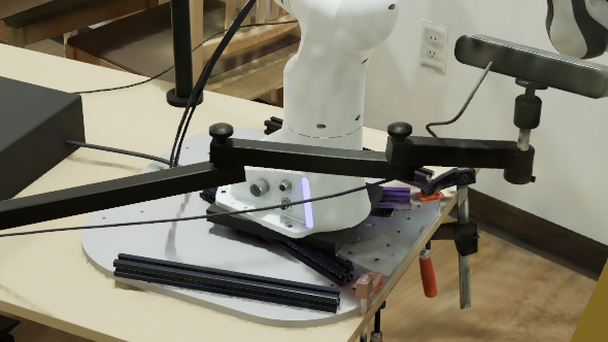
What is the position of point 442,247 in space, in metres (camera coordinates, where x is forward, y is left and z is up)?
(3.099, -0.348, -0.193)

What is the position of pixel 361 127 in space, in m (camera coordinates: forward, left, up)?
(1.692, -0.078, 0.060)

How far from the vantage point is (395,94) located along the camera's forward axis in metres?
3.210

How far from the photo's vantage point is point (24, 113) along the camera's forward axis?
1925 mm

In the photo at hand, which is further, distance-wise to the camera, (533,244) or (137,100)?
(533,244)

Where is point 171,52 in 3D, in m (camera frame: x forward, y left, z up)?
(3.036, 0.326, 0.293)

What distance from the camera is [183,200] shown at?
72.96 inches

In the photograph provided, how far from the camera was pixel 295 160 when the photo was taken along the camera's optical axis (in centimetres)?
128.1

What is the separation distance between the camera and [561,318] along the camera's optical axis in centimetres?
284.5

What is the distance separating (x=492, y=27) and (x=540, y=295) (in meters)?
0.645

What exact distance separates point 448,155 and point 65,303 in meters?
0.632

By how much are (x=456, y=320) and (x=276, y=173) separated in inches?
48.96

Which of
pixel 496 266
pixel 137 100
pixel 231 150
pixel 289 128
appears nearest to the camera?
pixel 231 150

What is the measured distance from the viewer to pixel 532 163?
1.285 meters

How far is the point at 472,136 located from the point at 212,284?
1.553m

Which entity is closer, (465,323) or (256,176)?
(256,176)

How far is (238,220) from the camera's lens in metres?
1.744

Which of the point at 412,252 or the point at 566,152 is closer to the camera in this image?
the point at 412,252

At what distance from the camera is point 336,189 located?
1696 mm

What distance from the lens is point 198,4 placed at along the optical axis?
2.694m

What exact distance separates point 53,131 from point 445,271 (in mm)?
1341

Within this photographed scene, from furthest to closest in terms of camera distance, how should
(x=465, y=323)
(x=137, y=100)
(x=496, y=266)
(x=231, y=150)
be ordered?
(x=496, y=266) → (x=465, y=323) → (x=137, y=100) → (x=231, y=150)

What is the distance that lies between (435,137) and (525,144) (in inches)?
3.67
